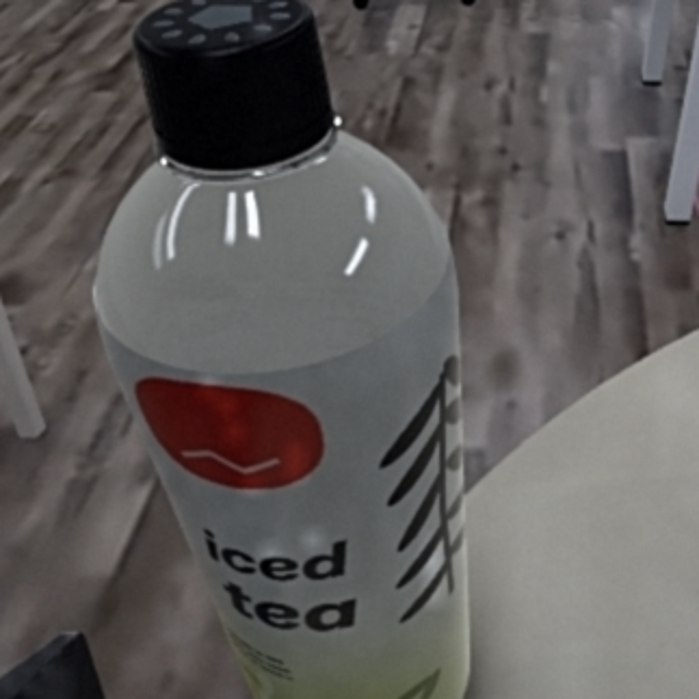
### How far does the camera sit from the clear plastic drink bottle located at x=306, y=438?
0.15 m

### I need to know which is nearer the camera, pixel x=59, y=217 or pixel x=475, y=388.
Pixel x=475, y=388

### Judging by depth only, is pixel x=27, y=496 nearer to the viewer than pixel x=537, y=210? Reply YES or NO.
YES

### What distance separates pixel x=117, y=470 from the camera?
1.36 m

